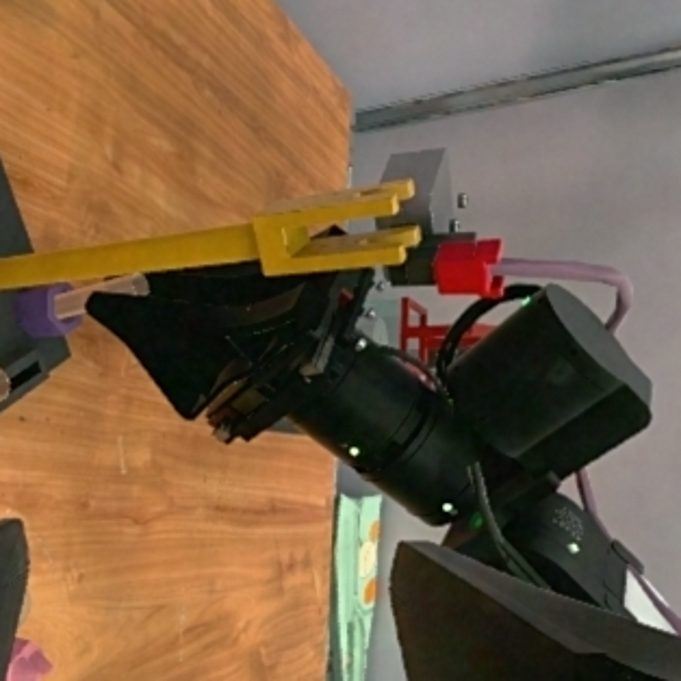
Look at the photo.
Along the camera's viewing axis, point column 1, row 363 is 36.9 centimeters out.
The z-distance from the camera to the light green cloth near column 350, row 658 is 83.5 centimeters.
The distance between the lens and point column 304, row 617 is 74.3 centimeters.
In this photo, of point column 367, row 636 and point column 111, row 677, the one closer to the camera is point column 111, row 677.
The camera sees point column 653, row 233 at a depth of 85.1 centimeters.
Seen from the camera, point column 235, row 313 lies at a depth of 34.1 centimeters.
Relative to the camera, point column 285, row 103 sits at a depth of 74.9 centimeters.
